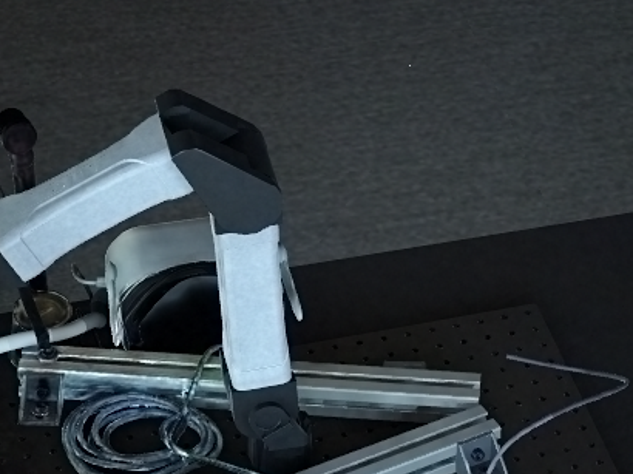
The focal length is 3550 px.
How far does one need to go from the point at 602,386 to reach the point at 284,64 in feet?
5.638

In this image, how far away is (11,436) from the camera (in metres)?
3.452

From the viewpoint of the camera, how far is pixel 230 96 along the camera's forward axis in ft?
16.760

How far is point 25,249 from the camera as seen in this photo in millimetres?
3168

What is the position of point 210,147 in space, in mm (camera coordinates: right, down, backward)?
(-93, -79, -3138)

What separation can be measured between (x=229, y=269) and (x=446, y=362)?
1.241 ft

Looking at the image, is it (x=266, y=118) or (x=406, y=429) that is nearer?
(x=406, y=429)

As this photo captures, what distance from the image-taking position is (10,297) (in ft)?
15.621

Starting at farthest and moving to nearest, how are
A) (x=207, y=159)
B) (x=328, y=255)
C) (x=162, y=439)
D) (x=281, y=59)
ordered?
(x=281, y=59), (x=328, y=255), (x=162, y=439), (x=207, y=159)

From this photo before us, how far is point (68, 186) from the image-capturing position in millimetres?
3166

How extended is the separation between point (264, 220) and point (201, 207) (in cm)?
173.0

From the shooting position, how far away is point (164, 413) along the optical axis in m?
3.466

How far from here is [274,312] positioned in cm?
328.6

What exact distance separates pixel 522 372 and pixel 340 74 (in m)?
1.674

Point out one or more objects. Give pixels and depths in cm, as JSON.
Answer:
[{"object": "coiled grey cable", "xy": [77, 416], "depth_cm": 345.2}]

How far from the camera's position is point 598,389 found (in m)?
3.528

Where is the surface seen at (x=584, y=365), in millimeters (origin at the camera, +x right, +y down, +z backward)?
(268, 128, -3557)

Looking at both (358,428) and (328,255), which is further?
(328,255)
